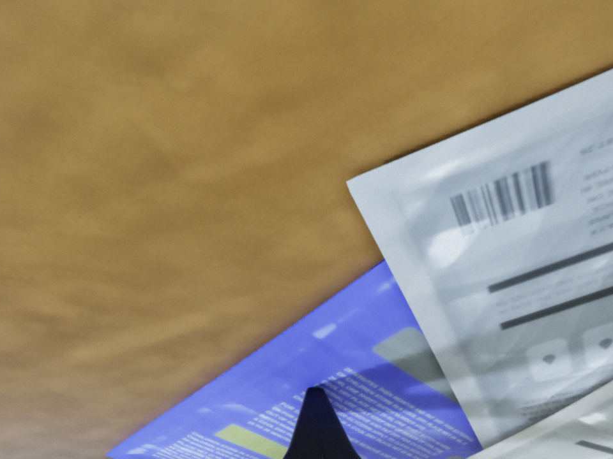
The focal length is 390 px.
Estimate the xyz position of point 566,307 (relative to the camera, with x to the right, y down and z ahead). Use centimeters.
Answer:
(6.3, 1.9, 9.8)

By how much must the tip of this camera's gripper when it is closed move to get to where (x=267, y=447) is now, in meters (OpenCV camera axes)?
(-0.017, 0.028, 0.021)

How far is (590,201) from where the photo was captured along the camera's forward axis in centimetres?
8.0

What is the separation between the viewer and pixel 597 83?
6.4 cm

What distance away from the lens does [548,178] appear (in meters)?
0.076

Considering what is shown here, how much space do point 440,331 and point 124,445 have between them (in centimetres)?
13.0

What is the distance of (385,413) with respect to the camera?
0.430ft

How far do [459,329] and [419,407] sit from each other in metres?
0.042

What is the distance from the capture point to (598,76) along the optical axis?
63 mm

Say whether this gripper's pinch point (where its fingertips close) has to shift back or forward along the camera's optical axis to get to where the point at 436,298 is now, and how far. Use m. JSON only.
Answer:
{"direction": "back", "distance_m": 0.033}

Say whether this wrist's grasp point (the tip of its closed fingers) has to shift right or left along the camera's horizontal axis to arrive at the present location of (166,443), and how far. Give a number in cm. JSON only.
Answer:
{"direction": "left", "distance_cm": 5.6}

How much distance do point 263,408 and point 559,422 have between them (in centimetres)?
8.9

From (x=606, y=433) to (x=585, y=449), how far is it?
11 mm

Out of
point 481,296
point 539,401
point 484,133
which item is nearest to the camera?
point 484,133

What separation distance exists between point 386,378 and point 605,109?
0.086 meters

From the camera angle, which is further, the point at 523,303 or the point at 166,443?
the point at 166,443

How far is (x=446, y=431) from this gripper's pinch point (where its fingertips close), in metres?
0.050

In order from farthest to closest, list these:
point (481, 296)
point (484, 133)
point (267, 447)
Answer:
point (267, 447)
point (481, 296)
point (484, 133)

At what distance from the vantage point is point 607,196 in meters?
0.079

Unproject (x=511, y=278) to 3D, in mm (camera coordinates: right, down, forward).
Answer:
(47, 11, 92)

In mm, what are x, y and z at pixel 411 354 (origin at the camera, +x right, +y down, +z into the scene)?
(29, 35, 111)

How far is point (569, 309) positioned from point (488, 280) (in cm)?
2.5

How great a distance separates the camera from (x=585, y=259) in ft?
0.292

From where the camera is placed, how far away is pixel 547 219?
3.23 inches

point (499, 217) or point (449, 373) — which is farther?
point (449, 373)

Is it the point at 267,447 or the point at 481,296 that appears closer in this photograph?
the point at 481,296

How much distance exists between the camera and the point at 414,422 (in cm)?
13.5
